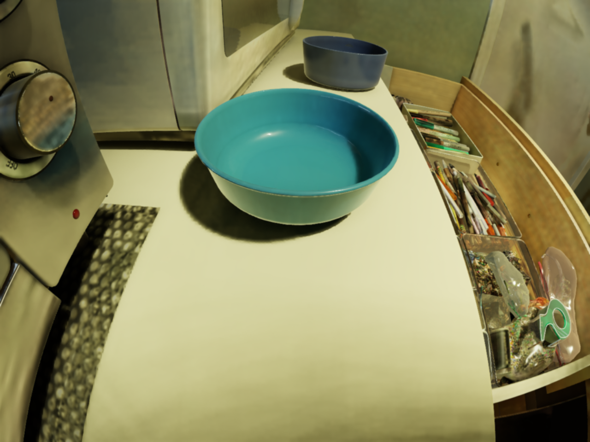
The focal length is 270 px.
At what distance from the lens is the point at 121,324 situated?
0.106 metres

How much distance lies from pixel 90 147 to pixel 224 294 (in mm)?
98

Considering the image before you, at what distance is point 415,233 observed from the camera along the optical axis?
15.2cm

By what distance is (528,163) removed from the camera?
0.380 m

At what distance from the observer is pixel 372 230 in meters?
0.152

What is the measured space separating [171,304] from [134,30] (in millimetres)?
168

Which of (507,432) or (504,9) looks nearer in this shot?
(507,432)

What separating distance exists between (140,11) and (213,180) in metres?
0.127

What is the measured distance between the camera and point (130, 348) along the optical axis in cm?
9.9

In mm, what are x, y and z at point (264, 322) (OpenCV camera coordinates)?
(-14, 46, 114)

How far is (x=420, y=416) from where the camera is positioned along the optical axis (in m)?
0.085

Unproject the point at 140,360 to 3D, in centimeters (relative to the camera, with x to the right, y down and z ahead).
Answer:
(-7.0, 6.3, 9.6)

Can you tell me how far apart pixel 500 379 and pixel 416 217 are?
0.975 ft

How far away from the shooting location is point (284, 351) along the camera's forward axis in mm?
106

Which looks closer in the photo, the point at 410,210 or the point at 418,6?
the point at 410,210

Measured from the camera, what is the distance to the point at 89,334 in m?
0.098

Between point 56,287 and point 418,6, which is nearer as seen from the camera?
point 56,287
